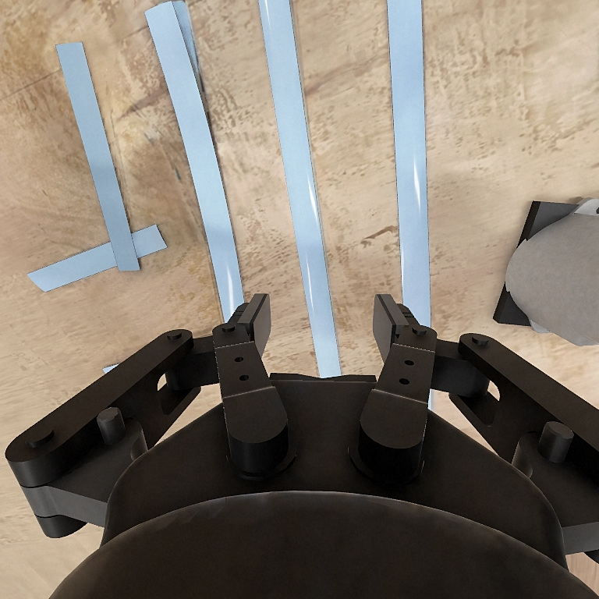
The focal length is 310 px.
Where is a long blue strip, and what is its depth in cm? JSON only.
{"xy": [416, 171], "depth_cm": 39.3}
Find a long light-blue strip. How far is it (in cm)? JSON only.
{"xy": [187, 86], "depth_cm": 37.1}
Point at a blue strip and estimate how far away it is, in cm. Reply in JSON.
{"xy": [80, 264], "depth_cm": 47.7}
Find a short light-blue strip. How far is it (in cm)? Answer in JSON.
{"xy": [91, 136], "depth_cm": 40.7}
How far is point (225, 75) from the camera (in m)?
0.374
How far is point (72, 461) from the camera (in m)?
0.069
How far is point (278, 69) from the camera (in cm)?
36.4
